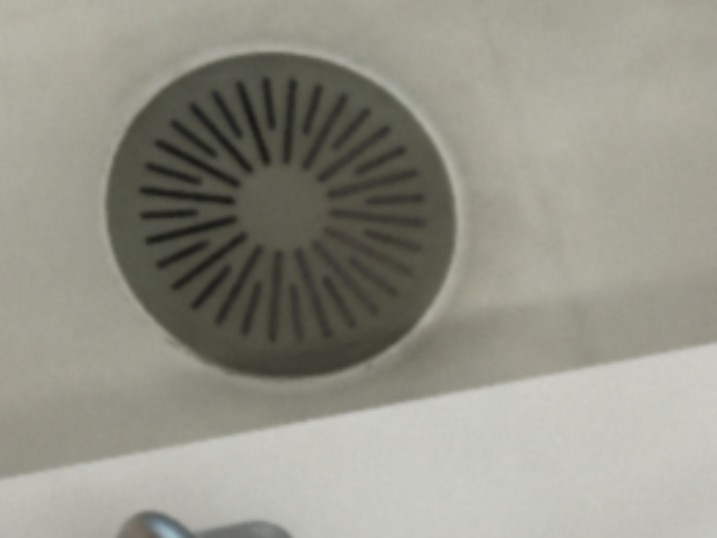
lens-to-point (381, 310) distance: 1.6 m
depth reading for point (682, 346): 1.6 m
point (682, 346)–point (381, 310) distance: 0.2 m
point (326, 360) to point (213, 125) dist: 0.2 m
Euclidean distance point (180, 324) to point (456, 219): 0.2 m
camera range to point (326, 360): 1.5 m
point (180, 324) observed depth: 1.5 m
